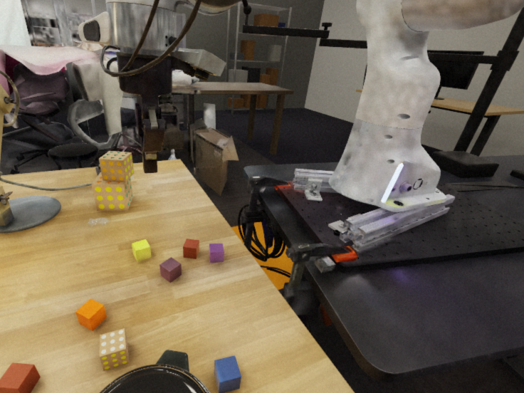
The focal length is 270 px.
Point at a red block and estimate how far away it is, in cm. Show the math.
Position in the image: (14, 381)
Edges: (4, 373), (32, 390)
Size in pixels = sqrt((32 - 4)^2 + (390 - 373)^2) = 33 px
True size: about 3.5 cm
Depth = focal length * true size / size in pixels = 270 * 3.5 / 33 = 28.6 cm
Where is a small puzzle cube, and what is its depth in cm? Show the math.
Position in the image: (117, 352)
Edges: (110, 332), (116, 366)
Size in pixels = sqrt((116 - 110)^2 + (366 - 332)^2) = 35 px
True size: about 4.0 cm
Depth = focal length * true size / size in pixels = 270 * 4.0 / 35 = 30.9 cm
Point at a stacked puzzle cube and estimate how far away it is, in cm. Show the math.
Position in the image: (108, 194)
Edges: (92, 191), (132, 191)
Size in pixels = 132 - 92 = 40 px
True size: about 9.3 cm
Depth = focal length * true size / size in pixels = 270 * 9.3 / 40 = 62.8 cm
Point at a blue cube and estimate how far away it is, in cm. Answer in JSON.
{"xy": [226, 381], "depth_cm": 29.9}
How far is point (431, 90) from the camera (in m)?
0.422
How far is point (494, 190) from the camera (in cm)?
73.0
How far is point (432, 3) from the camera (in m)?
0.360
